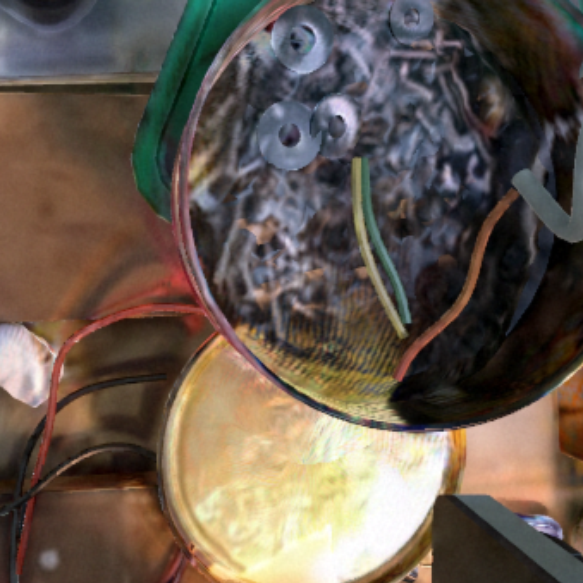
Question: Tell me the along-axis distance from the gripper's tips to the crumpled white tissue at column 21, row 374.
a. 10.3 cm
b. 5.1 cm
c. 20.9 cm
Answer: c.

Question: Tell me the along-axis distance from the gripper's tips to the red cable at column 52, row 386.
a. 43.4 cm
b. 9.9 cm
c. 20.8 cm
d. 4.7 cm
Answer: c.

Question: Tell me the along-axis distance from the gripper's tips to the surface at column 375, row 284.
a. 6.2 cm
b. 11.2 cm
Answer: b.

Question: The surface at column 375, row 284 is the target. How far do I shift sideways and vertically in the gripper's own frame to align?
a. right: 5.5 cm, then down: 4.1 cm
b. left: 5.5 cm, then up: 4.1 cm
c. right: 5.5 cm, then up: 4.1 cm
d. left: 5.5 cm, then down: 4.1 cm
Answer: c.

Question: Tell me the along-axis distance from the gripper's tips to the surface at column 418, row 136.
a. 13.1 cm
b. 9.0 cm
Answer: a.

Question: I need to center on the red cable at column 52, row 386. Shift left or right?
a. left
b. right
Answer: a.

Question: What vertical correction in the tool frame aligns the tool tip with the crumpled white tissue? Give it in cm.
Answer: Up: 0.2 cm.

